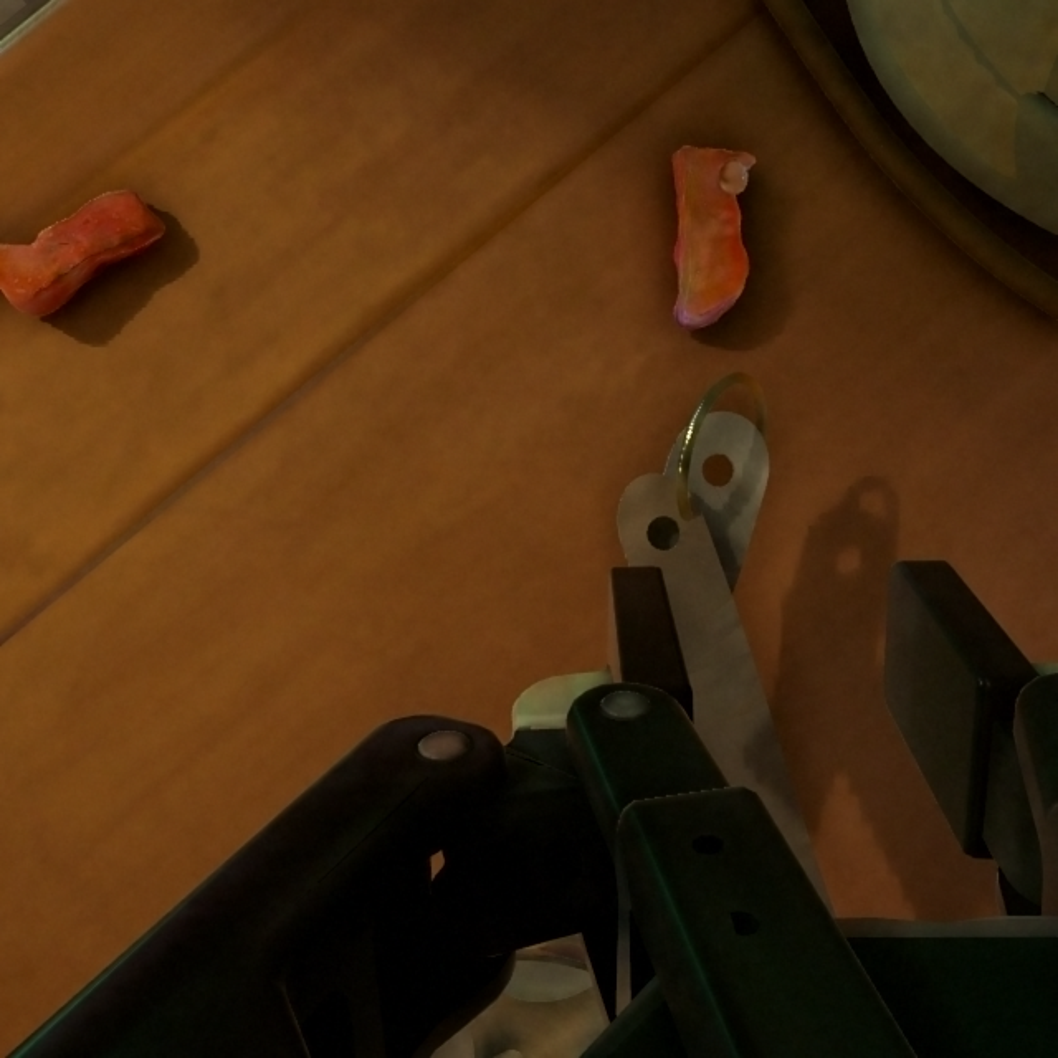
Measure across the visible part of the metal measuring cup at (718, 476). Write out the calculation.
True size ≈ 1.7 cm
Endpoints: (668, 461), (765, 490)
Size in pixels = √((765 − 668)² + (490 − 461)²) = 101 px
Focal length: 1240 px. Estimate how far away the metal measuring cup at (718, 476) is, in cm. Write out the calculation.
Distance from the camera = focal length × true size ÷ size in pixels = 1240 × 1.7 ÷ 101 = 20.9 cm
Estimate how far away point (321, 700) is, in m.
0.229
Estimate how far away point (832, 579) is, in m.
0.234
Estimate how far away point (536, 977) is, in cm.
22.4
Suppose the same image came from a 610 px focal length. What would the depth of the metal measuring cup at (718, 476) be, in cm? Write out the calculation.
Distance from the camera = focal length × true size ÷ size in pixels = 610 × 1.7 ÷ 101 = 10.3 cm
